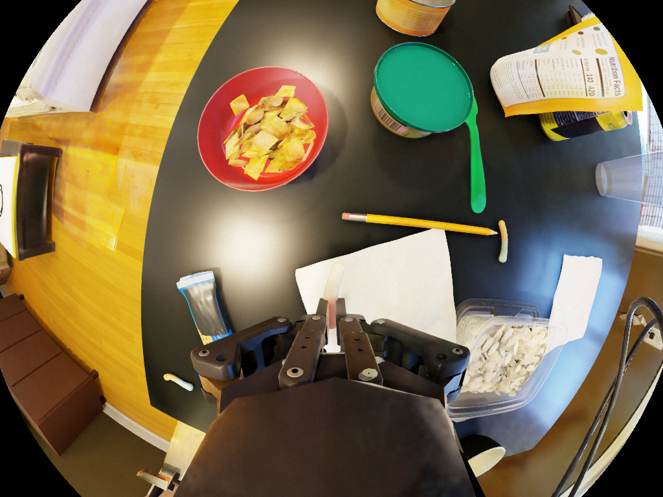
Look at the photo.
<question>How far in the gripper's pointing direction does the white napkin at (566, 301) lie beyond the fingertips (meters)?</question>
<answer>About 0.079 metres.</answer>
<question>How far must the arm move sideways so the gripper is aligned with the white napkin at (566, 301) (meters)?</question>
<answer>0.395 metres right.</answer>
<question>In the wrist camera's image, what's the vertical gap between the white napkin at (566, 301) and the gripper's pointing direction (meters)?</question>
<answer>0.052 metres down.</answer>
